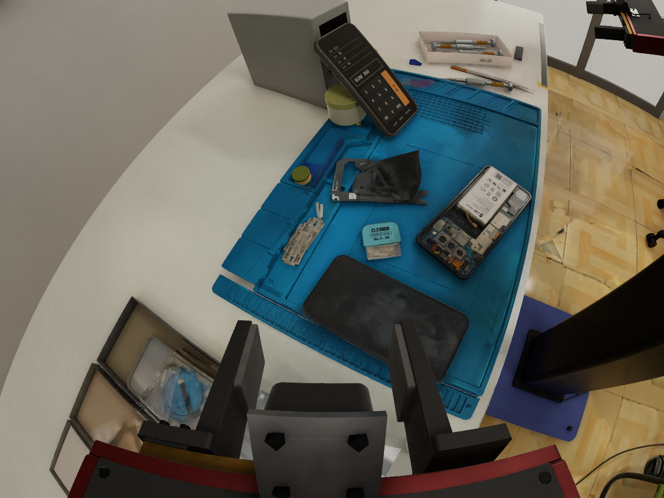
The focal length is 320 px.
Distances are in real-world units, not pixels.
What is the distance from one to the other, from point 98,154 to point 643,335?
1728mm

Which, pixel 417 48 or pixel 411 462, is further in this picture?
pixel 417 48

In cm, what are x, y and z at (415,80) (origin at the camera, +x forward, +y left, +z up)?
(46.1, -13.8, 27.7)

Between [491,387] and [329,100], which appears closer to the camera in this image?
[491,387]

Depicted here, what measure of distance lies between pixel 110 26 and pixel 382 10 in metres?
1.048

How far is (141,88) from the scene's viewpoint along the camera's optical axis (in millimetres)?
1097

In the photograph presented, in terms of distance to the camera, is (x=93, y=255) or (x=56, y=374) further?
(x=93, y=255)

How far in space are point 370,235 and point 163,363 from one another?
0.268 metres

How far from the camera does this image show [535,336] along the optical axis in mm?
849

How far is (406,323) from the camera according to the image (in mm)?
139

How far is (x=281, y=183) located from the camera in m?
0.383

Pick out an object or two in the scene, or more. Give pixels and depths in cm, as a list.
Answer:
- black phone [349,48]: 35.9 cm
- blue disc [181,382]: 28.2 cm
- razor blade [296,257]: 33.6 cm
- disassembled phone [460,236]: 31.7 cm

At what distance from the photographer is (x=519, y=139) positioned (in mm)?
377

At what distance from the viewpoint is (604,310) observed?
1.610 feet

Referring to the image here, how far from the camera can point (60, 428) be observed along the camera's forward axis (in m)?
0.278

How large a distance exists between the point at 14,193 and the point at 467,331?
1403 millimetres

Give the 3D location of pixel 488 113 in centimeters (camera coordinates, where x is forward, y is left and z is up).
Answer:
(40.8, -23.4, 20.3)

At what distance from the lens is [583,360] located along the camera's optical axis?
502 millimetres
